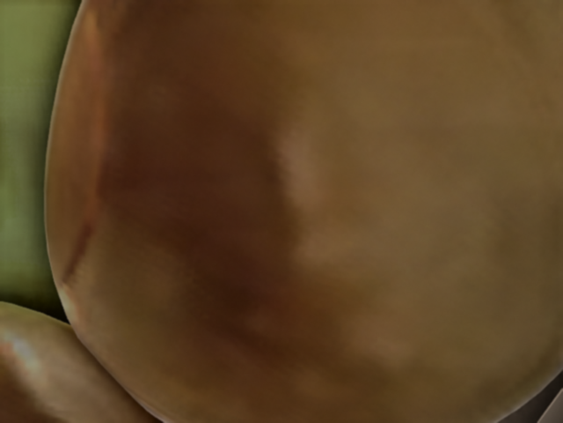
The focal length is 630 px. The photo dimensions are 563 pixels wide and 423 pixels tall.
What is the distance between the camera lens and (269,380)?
8.1 centimetres

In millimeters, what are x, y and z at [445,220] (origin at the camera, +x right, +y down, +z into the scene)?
(18, 1, 68)

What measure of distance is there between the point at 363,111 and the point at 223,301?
0.029 m

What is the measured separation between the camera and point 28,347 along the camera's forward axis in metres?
0.082

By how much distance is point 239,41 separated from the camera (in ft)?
0.203

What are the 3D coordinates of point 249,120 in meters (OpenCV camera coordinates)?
(-0.003, -0.009, 0.066)

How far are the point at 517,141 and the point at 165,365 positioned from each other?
5.1 cm

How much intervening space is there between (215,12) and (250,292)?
0.032 meters

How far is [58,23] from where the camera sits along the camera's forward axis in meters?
0.072

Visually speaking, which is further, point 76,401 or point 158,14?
point 76,401

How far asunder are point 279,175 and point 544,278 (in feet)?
0.104

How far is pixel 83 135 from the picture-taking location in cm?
7.0

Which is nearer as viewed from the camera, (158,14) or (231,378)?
(158,14)

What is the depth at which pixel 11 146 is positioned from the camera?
7.8cm

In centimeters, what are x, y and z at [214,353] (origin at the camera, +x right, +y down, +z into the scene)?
(-0.9, 1.8, 8.1)

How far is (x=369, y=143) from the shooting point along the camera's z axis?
65mm

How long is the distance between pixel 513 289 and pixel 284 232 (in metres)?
0.027

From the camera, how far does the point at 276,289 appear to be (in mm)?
75

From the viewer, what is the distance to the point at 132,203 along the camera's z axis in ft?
0.239
